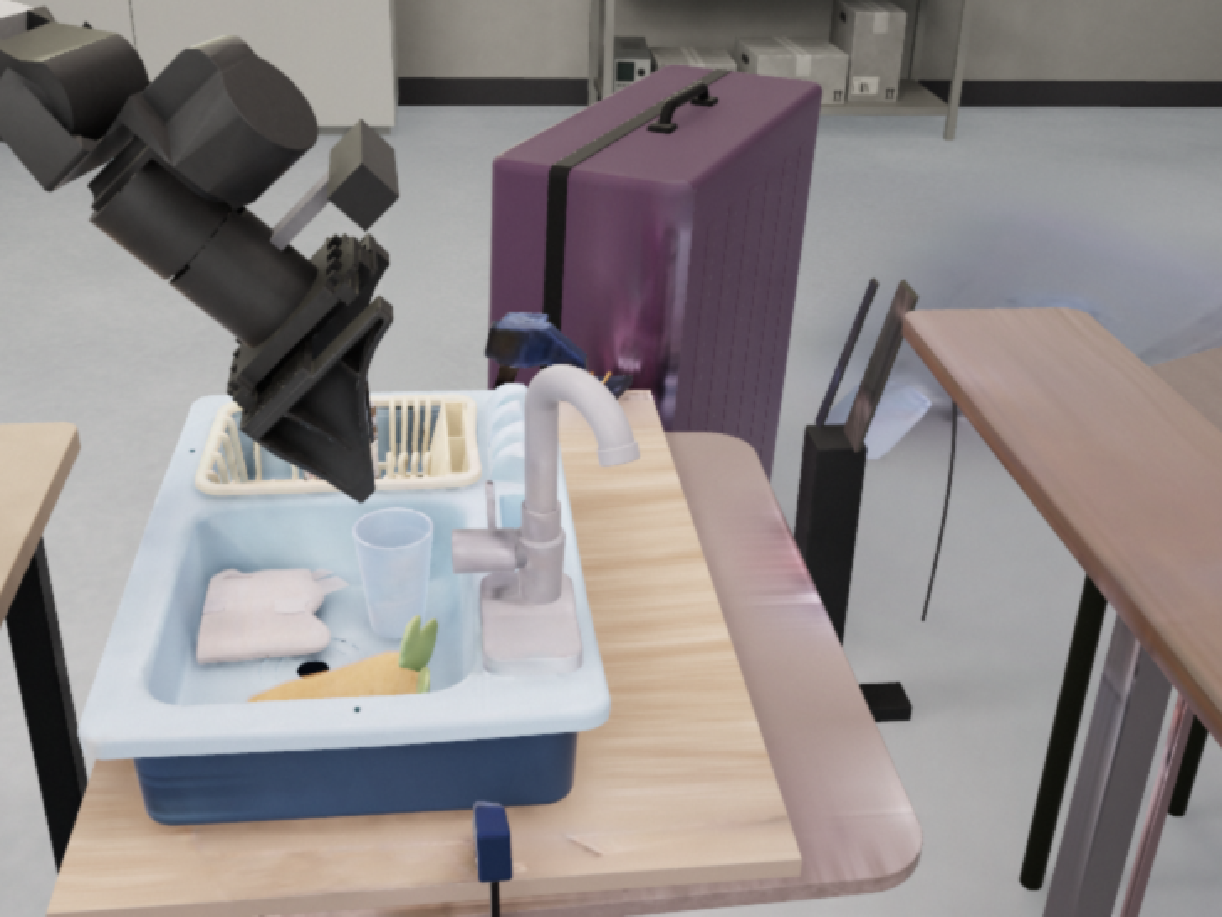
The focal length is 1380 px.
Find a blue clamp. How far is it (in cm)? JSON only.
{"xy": [519, 338], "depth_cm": 119.7}
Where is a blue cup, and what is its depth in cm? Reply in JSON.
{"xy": [385, 543], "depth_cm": 86.1}
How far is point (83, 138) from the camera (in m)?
0.669
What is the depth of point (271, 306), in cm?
71.9
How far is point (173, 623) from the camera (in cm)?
79.8
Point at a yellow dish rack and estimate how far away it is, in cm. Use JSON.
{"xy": [462, 459], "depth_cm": 97.6}
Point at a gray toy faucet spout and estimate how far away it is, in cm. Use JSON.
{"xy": [537, 501], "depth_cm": 75.0}
